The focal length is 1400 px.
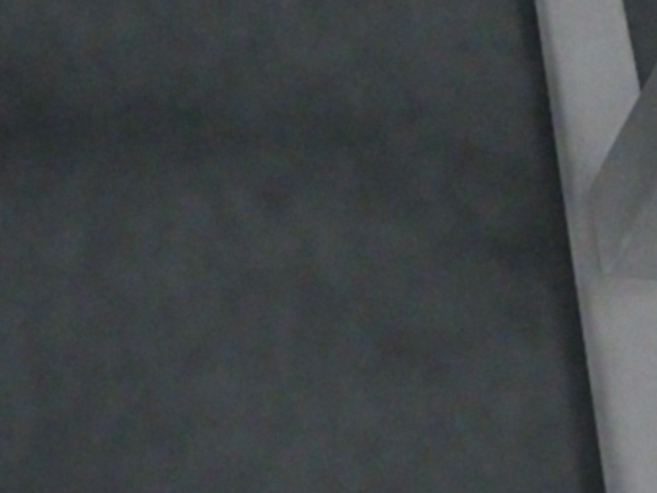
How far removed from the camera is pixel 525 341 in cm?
97.6

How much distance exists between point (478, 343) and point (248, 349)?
0.525ft

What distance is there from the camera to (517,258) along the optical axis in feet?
3.331

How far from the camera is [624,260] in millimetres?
962

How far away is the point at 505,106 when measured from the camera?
1.097 meters

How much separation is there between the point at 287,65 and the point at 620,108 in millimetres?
261

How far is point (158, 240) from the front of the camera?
3.180 ft

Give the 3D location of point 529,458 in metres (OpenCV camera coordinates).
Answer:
(0.132, 0.139, 0.925)

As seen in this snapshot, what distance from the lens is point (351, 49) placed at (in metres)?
1.102

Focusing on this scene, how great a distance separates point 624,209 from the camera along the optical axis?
94.6 centimetres

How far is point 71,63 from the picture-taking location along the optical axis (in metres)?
1.044

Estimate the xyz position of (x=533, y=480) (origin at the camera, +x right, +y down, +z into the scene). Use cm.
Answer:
(13.3, 15.1, 91.7)

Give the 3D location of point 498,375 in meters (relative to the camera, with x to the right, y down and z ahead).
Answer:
(0.116, 0.087, 0.957)

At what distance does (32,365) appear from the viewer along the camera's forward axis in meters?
0.900
